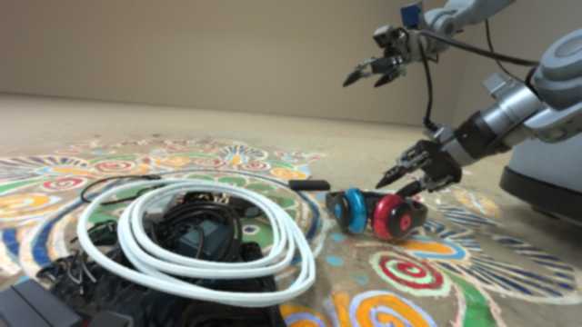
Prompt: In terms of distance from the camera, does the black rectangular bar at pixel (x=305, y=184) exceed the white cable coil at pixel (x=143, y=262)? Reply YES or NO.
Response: YES

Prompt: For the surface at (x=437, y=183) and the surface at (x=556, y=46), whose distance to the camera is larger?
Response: the surface at (x=437, y=183)

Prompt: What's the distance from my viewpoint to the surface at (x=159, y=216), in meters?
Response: 0.277 metres

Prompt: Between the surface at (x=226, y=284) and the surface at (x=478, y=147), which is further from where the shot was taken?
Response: the surface at (x=478, y=147)

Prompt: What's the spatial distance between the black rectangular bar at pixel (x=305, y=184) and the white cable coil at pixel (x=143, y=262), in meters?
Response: 0.426 metres

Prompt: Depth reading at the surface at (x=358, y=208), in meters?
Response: 0.393 metres

